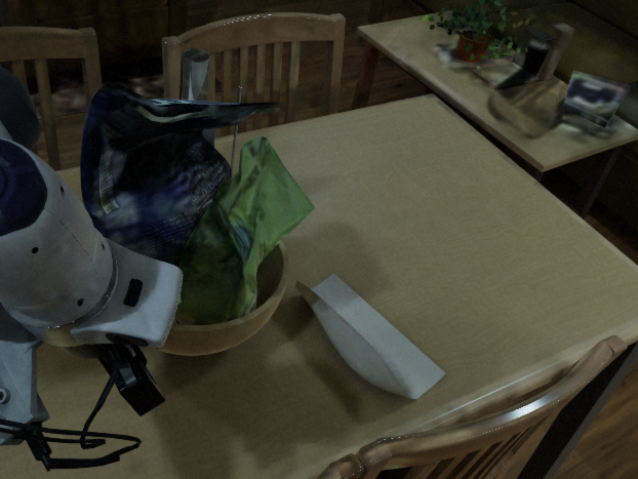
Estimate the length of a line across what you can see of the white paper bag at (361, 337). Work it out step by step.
Physical span ~ 25.2 cm
Endpoints: (298, 281), (423, 393)
Span in pixels = sqrt((423 - 298)**2 + (393 - 281)**2) = 168 px
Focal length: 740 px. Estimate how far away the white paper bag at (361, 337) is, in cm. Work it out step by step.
Distance from the camera = focal length * physical span / span in pixels = 740 * 25.2 / 168 = 111.0 cm
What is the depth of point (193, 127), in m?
0.973
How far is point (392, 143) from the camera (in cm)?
157.2
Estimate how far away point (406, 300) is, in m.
1.230
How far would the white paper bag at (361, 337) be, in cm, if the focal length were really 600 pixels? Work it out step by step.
Distance from the camera = focal length * physical span / span in pixels = 600 * 25.2 / 168 = 90.0 cm
